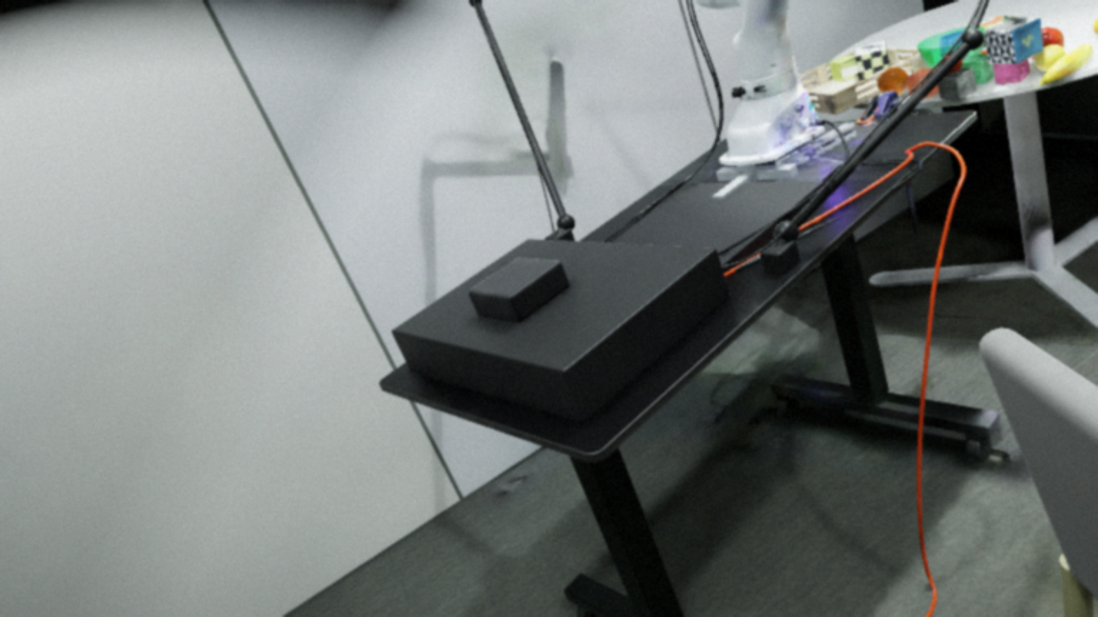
- the small dark box at (525, 290) how wide
- I'd say 16 cm.
- Tell me how far into the scene the large black box at (568, 354) sits, measured from the camera.
- Estimated at 119 cm.
- If I'm looking through this camera, how far away is the yellow banana at (1071, 66)?
- 181 cm or so.
- please estimate depth for the small dark box at (525, 290)
- Depth: 134 cm.
- Compute the norm of the vector from the small dark box at (525, 290) to the large black box at (568, 354).
- It comes to 19 cm.
